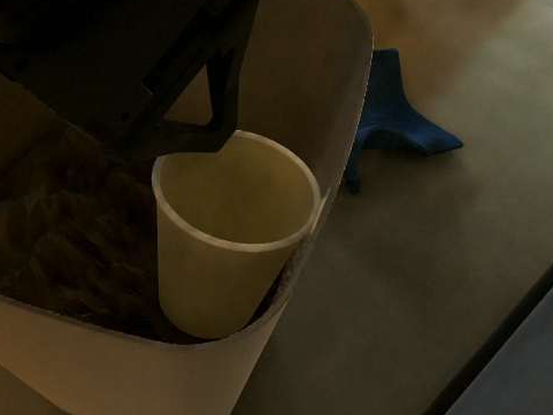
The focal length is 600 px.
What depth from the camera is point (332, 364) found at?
1.452ft

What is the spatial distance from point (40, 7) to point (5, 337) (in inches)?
5.11

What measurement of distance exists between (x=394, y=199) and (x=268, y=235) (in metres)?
0.28

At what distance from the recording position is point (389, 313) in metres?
0.47

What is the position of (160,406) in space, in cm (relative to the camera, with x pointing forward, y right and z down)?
(25.1, -4.9, 8.5)

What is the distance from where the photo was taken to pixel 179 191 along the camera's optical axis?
271 millimetres

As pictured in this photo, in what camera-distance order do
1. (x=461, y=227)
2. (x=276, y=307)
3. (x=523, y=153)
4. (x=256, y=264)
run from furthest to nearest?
(x=523, y=153) → (x=461, y=227) → (x=256, y=264) → (x=276, y=307)

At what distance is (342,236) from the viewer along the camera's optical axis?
1.680 feet

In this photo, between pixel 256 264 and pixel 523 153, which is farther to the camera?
pixel 523 153

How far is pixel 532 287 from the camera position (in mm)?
394

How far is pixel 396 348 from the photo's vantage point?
455mm

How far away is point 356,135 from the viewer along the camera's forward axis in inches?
20.00

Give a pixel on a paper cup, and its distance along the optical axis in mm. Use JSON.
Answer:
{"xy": [232, 222], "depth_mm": 296}

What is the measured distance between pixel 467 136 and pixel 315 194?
0.39m

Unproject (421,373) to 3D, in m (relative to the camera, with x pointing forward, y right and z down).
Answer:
(0.446, 0.106, 0.121)

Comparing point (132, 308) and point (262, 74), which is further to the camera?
point (262, 74)

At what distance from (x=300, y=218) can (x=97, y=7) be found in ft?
0.43

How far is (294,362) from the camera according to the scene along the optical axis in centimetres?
44.1
